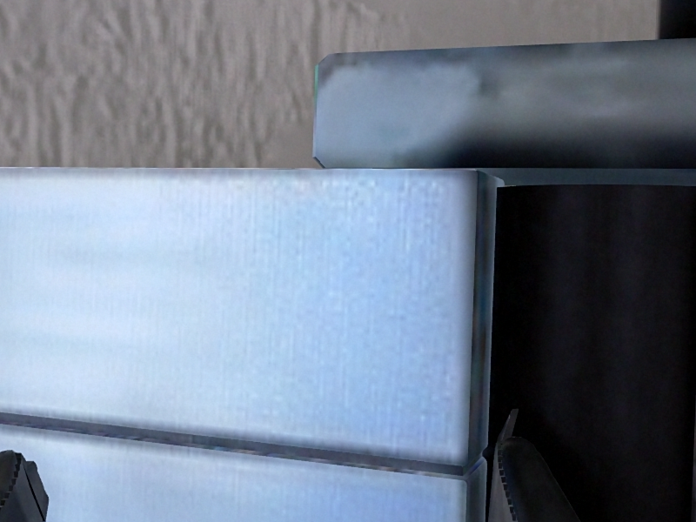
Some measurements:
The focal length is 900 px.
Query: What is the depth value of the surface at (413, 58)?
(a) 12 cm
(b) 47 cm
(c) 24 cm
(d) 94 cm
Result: a
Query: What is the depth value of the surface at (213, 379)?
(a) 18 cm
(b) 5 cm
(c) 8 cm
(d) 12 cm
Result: d
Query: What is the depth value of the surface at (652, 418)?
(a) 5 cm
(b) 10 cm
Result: b
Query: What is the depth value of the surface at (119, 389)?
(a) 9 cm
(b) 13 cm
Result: b
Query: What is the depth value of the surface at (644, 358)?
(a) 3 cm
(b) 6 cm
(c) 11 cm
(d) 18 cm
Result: c
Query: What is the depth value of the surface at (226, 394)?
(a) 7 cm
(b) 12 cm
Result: b
